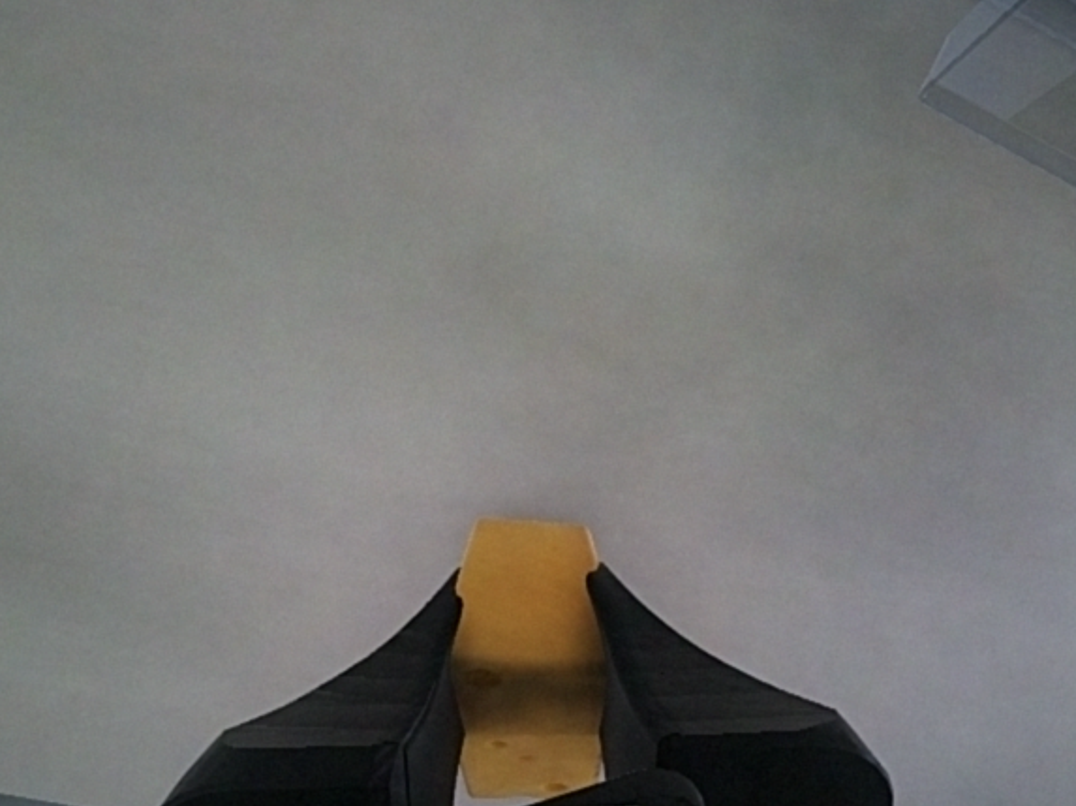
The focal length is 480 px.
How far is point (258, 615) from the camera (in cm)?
16.9
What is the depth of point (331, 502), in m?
0.172
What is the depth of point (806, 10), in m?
0.192
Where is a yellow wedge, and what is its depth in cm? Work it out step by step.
Position in the image: (534, 572)
Endpoints: (528, 520), (528, 796)
Size in the image = 796 − 520 = 276 px
True size ≈ 6.7 cm
Depth = focal length × true size / size in the image = 480 × 6.7 / 276 = 11.7 cm
